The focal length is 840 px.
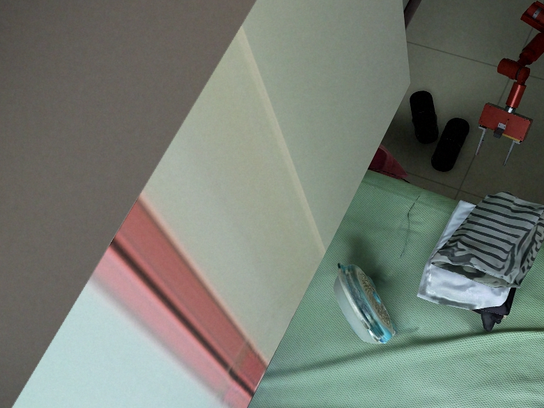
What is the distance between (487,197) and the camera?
2661 mm

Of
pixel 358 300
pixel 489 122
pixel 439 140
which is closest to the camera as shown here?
pixel 358 300

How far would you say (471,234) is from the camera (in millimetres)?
2559

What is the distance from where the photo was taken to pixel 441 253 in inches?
100.02

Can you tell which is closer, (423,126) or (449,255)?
(449,255)

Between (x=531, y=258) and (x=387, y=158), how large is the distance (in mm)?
759

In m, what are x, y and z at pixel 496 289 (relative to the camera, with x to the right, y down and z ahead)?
(0.672, 0.255, 2.496)

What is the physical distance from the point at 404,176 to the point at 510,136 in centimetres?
41.2

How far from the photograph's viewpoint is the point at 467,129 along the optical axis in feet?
11.103

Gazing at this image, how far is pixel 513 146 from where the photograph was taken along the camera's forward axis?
2832mm

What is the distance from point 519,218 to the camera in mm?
2550

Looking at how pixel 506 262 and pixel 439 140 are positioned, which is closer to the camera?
pixel 506 262

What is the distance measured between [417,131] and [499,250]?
1.004m

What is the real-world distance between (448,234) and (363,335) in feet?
1.431

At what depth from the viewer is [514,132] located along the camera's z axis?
280.9 centimetres

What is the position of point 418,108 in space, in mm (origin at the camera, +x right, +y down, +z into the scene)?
(611, -396, 3478)

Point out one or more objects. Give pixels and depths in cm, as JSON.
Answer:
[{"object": "black slipper", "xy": [423, 121], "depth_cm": 339.7}, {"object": "black folded garment", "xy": [490, 314], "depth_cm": 253.0}]

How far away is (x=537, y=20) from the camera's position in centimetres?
289.4
